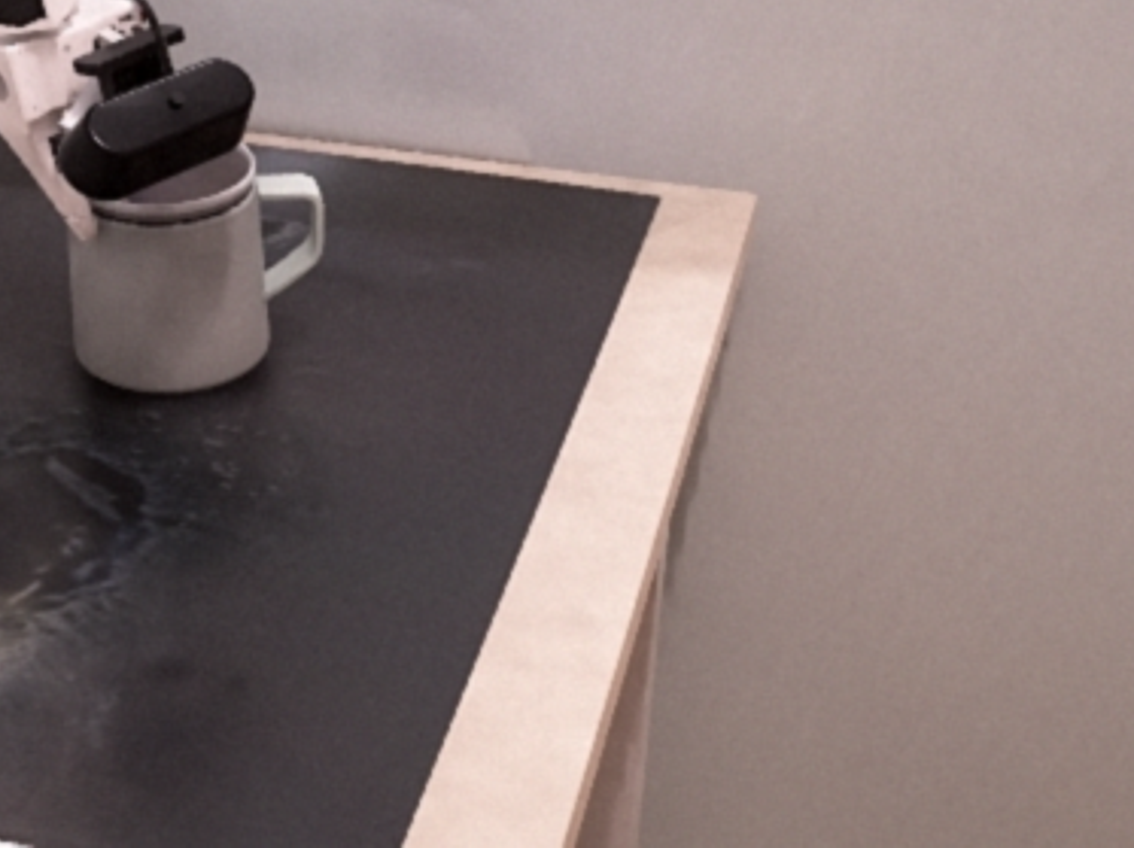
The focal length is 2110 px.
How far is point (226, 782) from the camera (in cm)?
72.8
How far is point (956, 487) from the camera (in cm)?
125.5
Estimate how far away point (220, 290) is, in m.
0.95
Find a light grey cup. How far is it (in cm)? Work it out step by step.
Position in the image: (141, 317)
Edge pixels: (70, 276), (315, 261)
Size in pixels = √((315 − 70)² + (276 − 261)²) = 245 px
True size ≈ 11.3 cm
Depth = focal length × true size ÷ size in pixels = 2110 × 11.3 ÷ 245 = 97.3 cm
